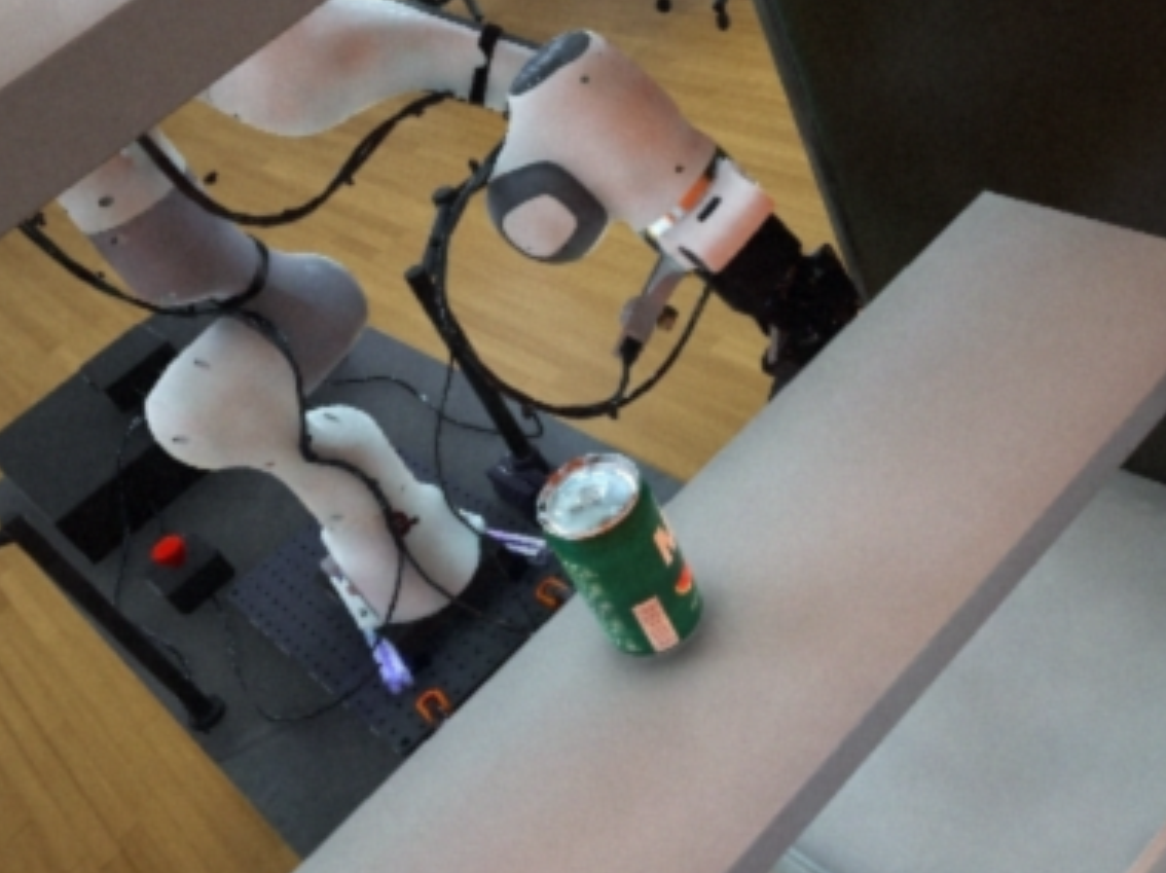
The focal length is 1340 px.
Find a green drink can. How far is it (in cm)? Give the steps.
Location: (618, 538)
Endpoints: (573, 463), (668, 653)
Apparent size = sqrt((668 - 573)^2 + (653 - 463)^2) = 212 px
Real size ≈ 11.1 cm
Distance from the camera = focal length * real size / apparent size = 1340 * 11.1 / 212 = 70.2 cm
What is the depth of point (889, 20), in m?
1.147
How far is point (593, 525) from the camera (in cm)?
64.0
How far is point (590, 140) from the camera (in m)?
0.928
